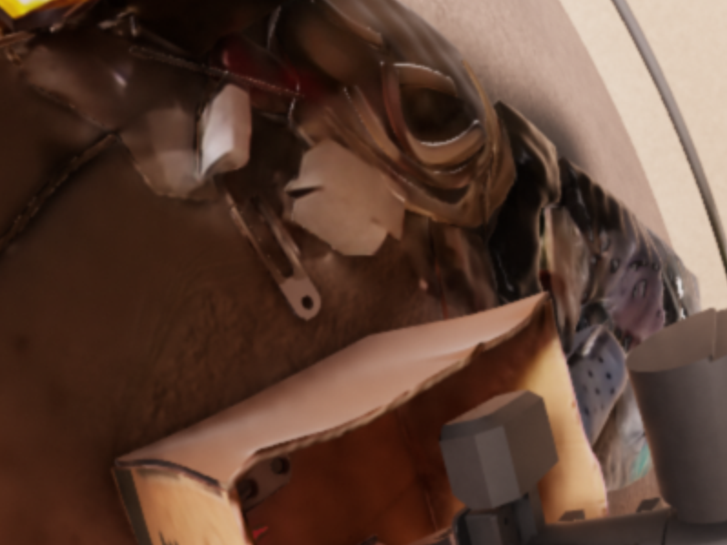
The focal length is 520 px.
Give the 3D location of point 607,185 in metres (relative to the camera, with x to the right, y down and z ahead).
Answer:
(0.553, -0.183, 1.083)

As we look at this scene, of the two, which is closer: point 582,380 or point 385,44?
point 385,44

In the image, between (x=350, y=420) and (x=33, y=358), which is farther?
(x=33, y=358)

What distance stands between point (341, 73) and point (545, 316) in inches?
8.24

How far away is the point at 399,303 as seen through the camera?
0.413m

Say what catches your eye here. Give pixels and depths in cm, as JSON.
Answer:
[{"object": "forked plate", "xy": [294, 296], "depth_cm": 33.1}, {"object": "paper scrap", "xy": [358, 206], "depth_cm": 34.2}, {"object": "crumpled plastic film", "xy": [71, 59], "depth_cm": 24.6}]

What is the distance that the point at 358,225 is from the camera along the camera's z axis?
345 millimetres

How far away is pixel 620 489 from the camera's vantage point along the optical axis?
67.1 centimetres

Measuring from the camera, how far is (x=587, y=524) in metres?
0.203

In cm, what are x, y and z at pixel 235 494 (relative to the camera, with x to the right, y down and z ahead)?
(-3.3, 6.1, 13.1)

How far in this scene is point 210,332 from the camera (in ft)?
0.928

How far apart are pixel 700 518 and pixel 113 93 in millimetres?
338

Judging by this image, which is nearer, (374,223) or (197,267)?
(197,267)

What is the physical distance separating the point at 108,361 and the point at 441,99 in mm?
335

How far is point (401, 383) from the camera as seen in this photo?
0.195 meters

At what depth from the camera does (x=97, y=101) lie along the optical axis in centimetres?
25.6

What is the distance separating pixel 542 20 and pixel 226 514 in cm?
139.5

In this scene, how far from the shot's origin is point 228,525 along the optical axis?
0.132 meters
